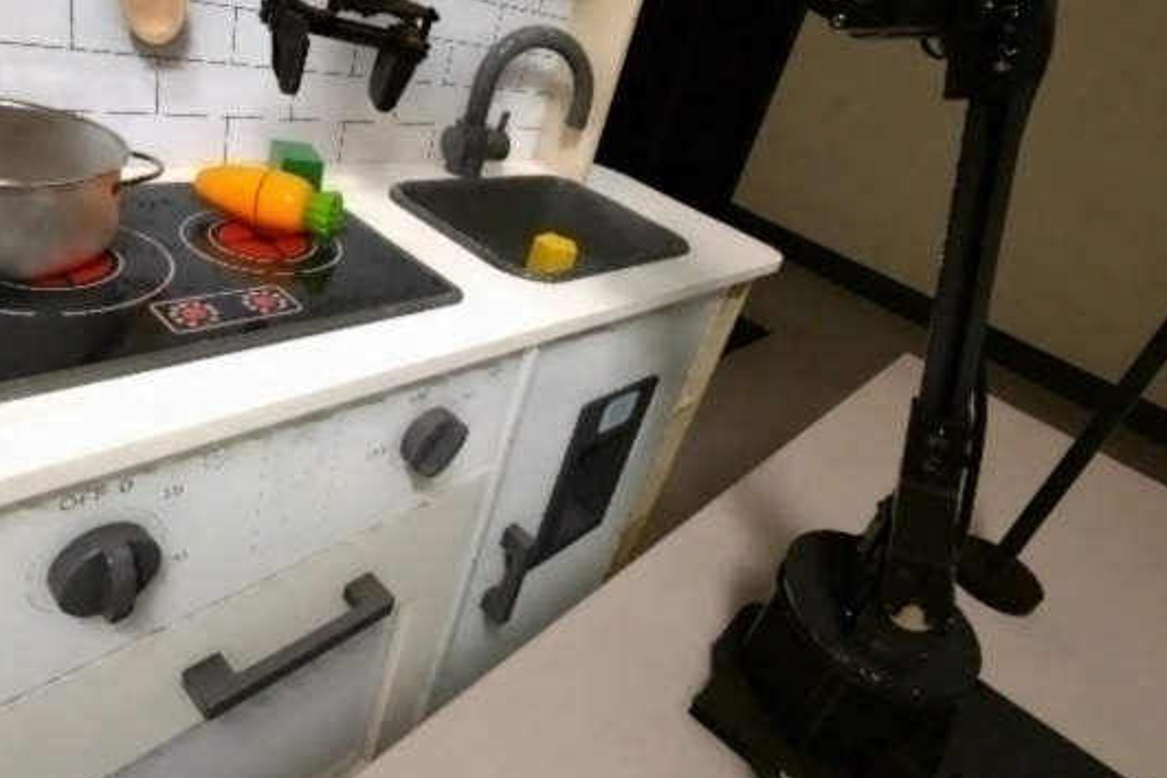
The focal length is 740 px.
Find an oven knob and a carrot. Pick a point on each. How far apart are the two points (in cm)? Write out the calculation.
Oven knob: at (436, 449), depth ≈ 42.5 cm
Carrot: at (308, 207), depth ≈ 44.1 cm
Gap in the image plane ≈ 16.3 cm
Depth gap = 44.1 - 42.5 = 1.6 cm
Distance = √(gap in the image plane² + depth gap²) = √(16.3² + 1.6²) = 16.4 cm
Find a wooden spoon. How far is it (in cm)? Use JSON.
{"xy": [150, 7], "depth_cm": 43.9}
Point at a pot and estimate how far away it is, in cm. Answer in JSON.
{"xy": [42, 172], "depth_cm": 40.3}
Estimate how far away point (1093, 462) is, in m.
0.801
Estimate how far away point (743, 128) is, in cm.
204.2
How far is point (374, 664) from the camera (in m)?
0.561
